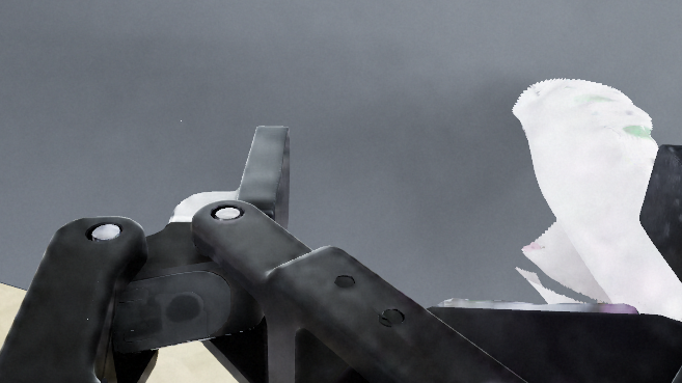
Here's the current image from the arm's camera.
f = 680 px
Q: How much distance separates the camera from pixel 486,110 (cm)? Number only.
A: 47.1
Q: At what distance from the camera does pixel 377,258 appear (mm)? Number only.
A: 535
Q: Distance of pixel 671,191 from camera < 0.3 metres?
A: yes
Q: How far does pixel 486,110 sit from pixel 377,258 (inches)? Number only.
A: 5.8
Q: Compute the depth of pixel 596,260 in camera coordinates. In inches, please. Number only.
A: 11.7
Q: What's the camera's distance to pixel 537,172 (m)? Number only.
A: 0.348
